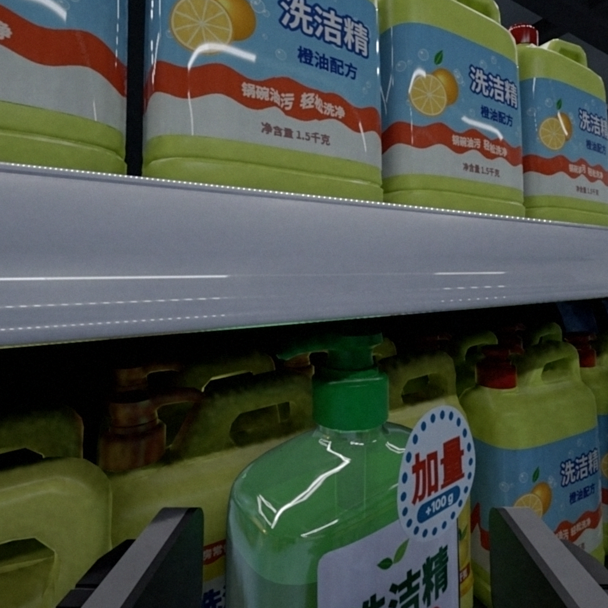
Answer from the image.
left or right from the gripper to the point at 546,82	Right
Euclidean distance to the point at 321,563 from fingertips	7.6 cm
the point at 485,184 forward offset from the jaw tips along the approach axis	20.7 cm
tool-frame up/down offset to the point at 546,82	23.0 cm up
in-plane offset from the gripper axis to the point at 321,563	0.8 cm left; 4.3 cm down
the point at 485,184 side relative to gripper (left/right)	Right
